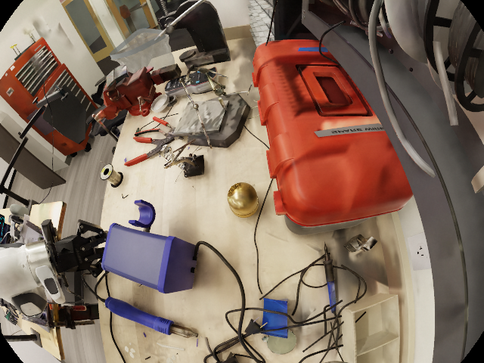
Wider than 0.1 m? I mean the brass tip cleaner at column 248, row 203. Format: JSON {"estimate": false}
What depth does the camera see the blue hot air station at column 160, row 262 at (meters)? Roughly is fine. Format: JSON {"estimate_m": 0.28}
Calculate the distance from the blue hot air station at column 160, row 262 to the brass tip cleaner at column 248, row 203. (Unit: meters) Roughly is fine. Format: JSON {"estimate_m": 0.20}
